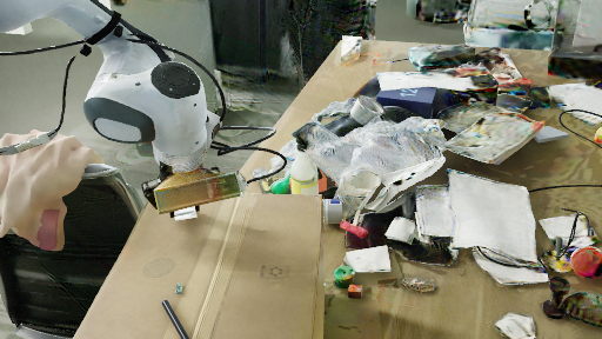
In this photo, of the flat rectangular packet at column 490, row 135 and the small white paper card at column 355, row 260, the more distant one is the flat rectangular packet.
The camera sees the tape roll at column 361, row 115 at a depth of 1.72 m.
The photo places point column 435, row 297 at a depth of 1.30 m.
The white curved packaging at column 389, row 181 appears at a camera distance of 1.55 m.
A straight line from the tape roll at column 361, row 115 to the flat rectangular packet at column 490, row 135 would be 0.37 m long.
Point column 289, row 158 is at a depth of 1.65 m.
